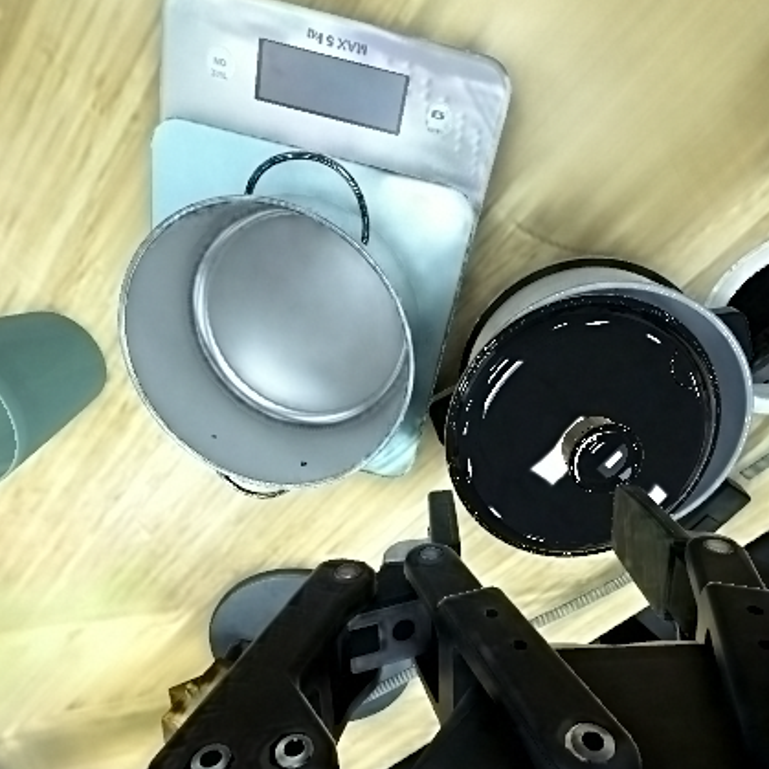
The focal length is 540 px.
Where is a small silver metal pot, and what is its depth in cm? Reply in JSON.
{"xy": [278, 316], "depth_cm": 26.2}
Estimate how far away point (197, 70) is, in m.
0.229
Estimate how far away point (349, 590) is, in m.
0.107
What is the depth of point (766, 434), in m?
0.294
